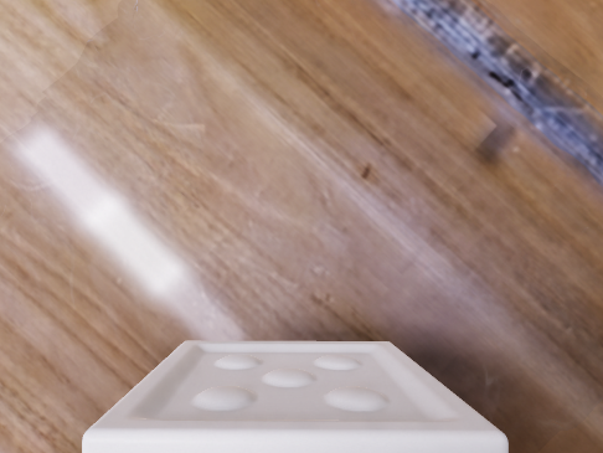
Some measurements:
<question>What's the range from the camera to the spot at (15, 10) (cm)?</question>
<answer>Looks like 16.3 centimetres.</answer>
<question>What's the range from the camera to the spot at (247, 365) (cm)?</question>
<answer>Looks like 8.0 centimetres.</answer>
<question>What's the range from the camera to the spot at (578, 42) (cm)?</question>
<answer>Looks like 17.7 centimetres.</answer>
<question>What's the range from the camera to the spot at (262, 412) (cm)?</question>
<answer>Looks like 5.7 centimetres.</answer>
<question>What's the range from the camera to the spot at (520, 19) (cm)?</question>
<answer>Looks like 17.6 centimetres.</answer>
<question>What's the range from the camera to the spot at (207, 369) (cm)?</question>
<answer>Looks like 7.9 centimetres.</answer>
